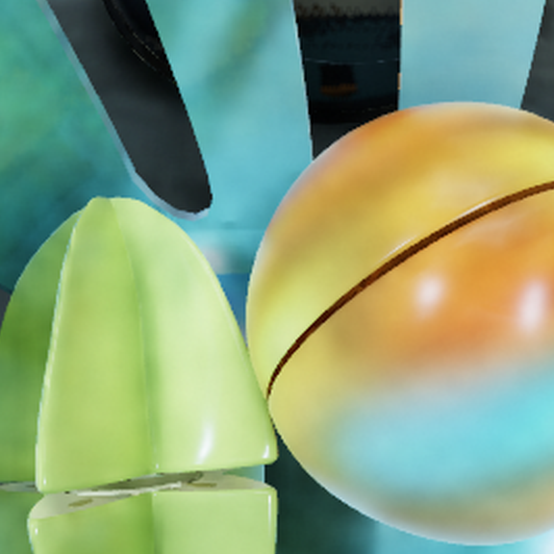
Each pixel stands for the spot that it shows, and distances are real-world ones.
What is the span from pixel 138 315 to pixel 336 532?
5.4 centimetres

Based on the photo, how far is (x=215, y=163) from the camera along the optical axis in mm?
97

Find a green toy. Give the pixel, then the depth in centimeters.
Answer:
(126,315), 7.7 centimeters

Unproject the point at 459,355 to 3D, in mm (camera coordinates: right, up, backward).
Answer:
(16, -6, -49)

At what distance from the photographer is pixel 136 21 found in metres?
0.13

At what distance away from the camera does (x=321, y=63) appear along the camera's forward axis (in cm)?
11.8

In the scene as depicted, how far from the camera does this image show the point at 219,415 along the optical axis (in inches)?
2.83

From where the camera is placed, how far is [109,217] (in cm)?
8.4

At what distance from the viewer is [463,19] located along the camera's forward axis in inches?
2.69

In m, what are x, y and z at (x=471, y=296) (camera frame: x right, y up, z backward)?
(0.017, -0.001, -0.049)

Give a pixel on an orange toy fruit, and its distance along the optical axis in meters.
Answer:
(536, 334), 0.048 meters

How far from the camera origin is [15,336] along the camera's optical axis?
0.263 feet

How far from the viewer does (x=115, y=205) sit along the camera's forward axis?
3.47 inches

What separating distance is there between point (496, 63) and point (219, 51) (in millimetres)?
39
